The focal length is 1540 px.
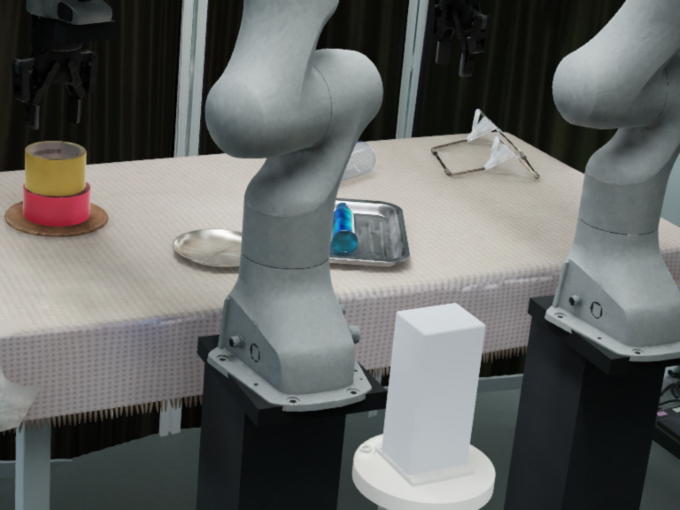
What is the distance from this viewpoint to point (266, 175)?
6.120 feet

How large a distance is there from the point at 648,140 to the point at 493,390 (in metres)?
1.413

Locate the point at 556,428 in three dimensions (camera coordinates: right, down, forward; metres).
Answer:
(0.306, 0.245, 2.177)

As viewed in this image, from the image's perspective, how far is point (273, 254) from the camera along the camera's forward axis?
1.851 m

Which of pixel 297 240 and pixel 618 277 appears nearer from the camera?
pixel 297 240

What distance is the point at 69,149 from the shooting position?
2363mm

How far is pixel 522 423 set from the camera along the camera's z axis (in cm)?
225.8

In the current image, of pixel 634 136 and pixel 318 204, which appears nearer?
pixel 318 204

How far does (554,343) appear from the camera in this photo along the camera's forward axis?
216.2cm

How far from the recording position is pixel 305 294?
186.6 centimetres

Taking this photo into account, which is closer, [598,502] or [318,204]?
[318,204]

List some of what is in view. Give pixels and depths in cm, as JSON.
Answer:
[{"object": "round steel plate", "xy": [189, 243], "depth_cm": 230.8}, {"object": "brown round coaster", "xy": [27, 226], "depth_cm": 230.9}, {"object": "metal wire rack", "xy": [486, 128], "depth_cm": 288.2}, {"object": "yellow tape", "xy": [58, 173], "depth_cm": 229.5}, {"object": "red tape", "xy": [78, 204], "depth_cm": 232.3}]

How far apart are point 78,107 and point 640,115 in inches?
32.50

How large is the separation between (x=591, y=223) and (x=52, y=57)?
802mm

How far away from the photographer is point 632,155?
2.056m

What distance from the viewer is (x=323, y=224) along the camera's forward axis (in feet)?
6.093

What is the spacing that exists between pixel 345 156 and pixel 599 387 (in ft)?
1.769

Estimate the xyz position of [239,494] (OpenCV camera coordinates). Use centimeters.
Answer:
(-12.6, 30.0, 193.0)
